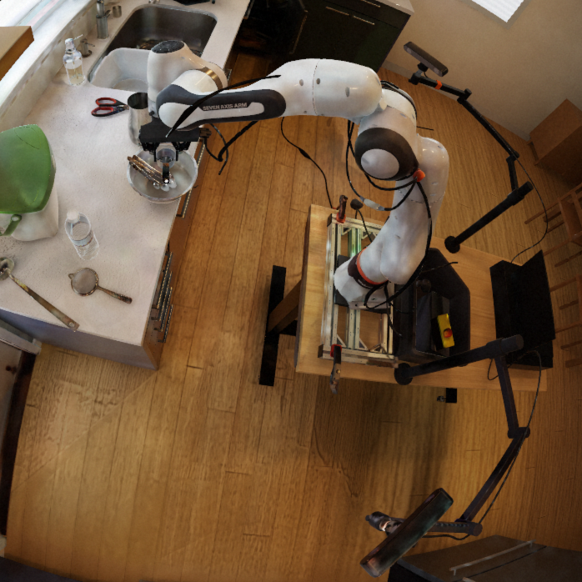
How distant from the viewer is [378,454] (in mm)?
1855

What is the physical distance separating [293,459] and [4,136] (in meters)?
1.78

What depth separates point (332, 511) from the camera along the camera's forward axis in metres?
1.69

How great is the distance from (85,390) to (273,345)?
3.094 ft

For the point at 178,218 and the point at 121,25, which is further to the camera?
the point at 121,25

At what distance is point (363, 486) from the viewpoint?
5.823 ft

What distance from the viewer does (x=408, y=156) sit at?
1.901 ft

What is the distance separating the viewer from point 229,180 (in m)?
2.11

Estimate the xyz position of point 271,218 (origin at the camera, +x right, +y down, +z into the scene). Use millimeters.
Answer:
(-112, -426, 2112)

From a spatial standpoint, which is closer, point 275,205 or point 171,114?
point 171,114

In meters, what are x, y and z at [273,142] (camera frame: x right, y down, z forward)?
(-0.105, -0.992, 2.308)

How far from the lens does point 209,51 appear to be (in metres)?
1.22

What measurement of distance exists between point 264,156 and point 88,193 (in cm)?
152.8

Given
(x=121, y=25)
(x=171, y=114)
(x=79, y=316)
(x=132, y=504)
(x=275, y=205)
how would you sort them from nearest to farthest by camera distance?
1. (x=171, y=114)
2. (x=79, y=316)
3. (x=121, y=25)
4. (x=132, y=504)
5. (x=275, y=205)

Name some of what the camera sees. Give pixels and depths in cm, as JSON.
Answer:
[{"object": "white bin", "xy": [7, 195], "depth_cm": 60.8}, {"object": "small round strainer", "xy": [82, 280], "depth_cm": 80.7}]

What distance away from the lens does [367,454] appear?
1.84 metres

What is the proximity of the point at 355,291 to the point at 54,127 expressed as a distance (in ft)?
3.62

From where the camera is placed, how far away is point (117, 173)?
37.23 inches
